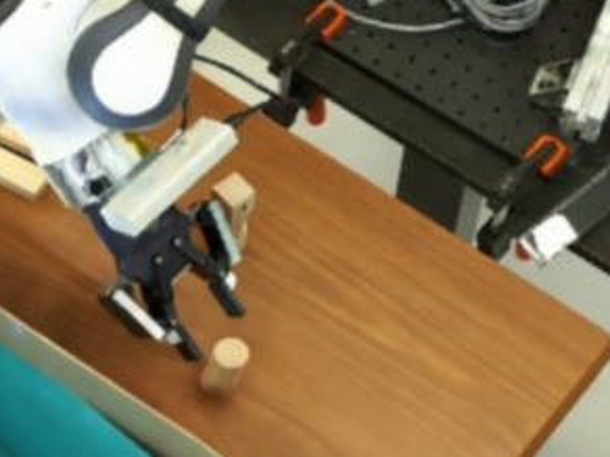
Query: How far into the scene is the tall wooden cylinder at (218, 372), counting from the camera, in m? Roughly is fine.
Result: Around 2.3m
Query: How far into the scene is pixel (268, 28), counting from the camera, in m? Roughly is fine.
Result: Around 2.6m
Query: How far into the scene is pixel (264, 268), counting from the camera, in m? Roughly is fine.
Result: Around 2.4m
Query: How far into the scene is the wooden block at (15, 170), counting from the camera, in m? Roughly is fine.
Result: Around 2.4m
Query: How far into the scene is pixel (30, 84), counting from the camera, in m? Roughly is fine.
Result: Around 2.2m
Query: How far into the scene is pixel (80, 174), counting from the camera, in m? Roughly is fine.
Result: Around 2.2m
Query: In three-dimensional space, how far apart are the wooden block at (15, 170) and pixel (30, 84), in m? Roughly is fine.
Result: Around 0.3m
